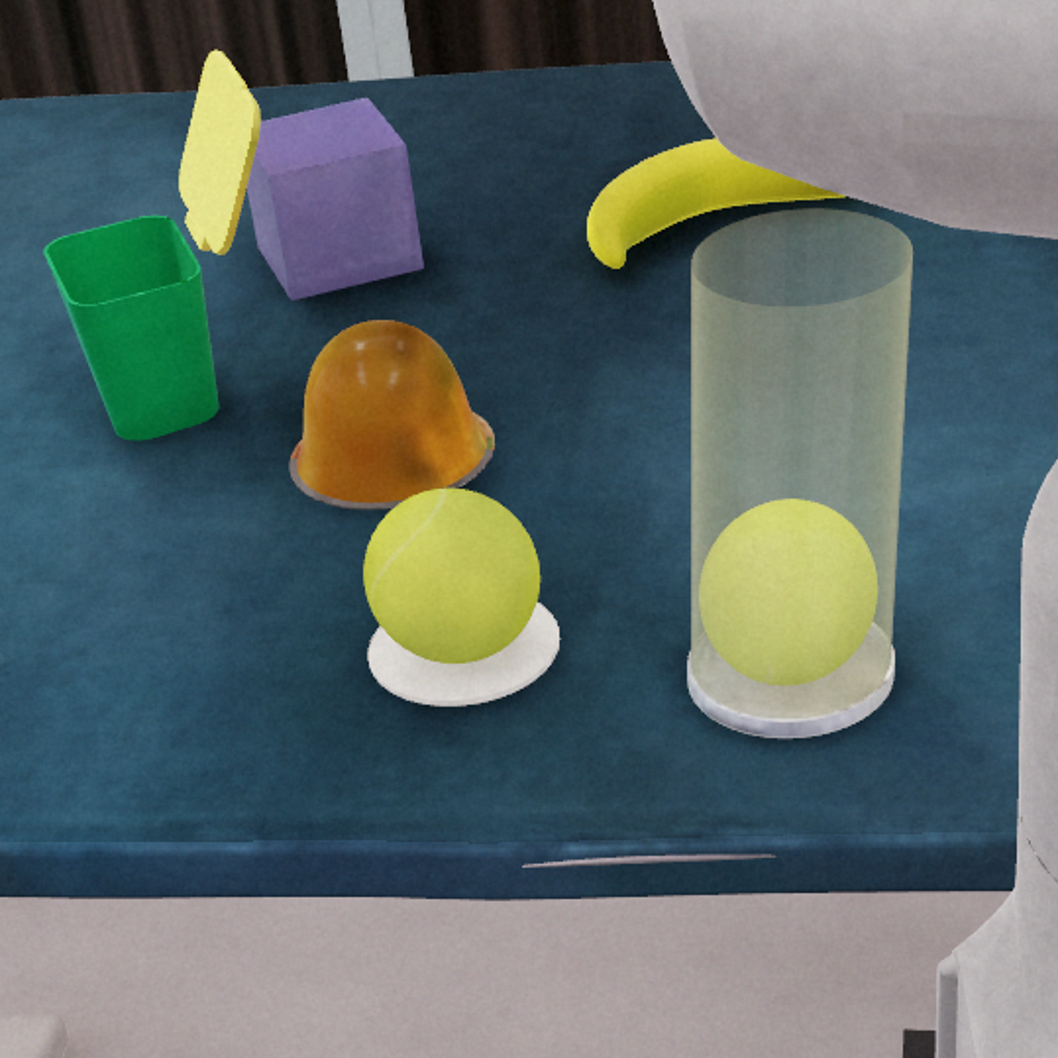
Q1. Could you estimate how far the transparent canister seen at (795,631) is from the camera?
A1. Roughly 77.2 centimeters.

Q2. Could you estimate how far the orange snack cup is from the camera?
A2. Roughly 94.2 centimeters.

Q3. Could you estimate how far the purple block is from the camera?
A3. Roughly 111.3 centimeters.

Q4. Could you estimate how far the tennis ball seen at (479,566) is from the camera?
A4. Roughly 81.1 centimeters.

Q5. Could you estimate how far the green box seen at (154,389) is from the camera?
A5. Roughly 100.9 centimeters.

Q6. Give the true size of the transparent canister seen at (795,631) along its longest axis.
A6. Probably 18.0 centimeters.

Q7. Planning a pinch grasp on the tennis ball seen at (479,566): how wide is it?
A7. Maybe 6.4 centimeters.

